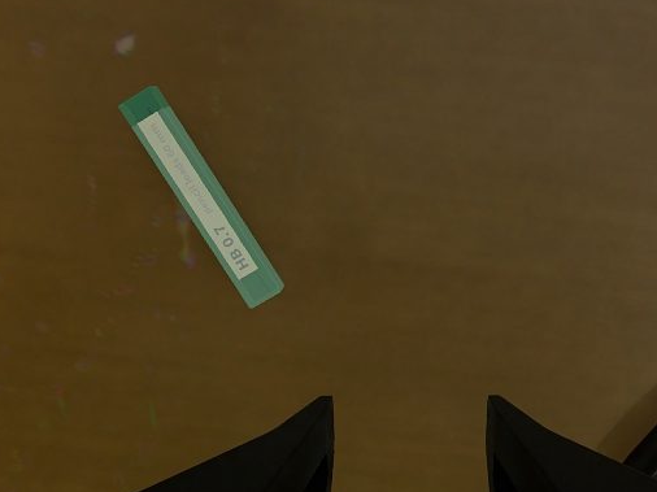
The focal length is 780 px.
To point right at the clear green lead case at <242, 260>, the image-frame shift for the gripper is up.
To point right at the spot at <162, 151>, the image-frame shift for the gripper is up.
To point right at the spot at <227, 244>, the image-frame shift for the gripper is up.
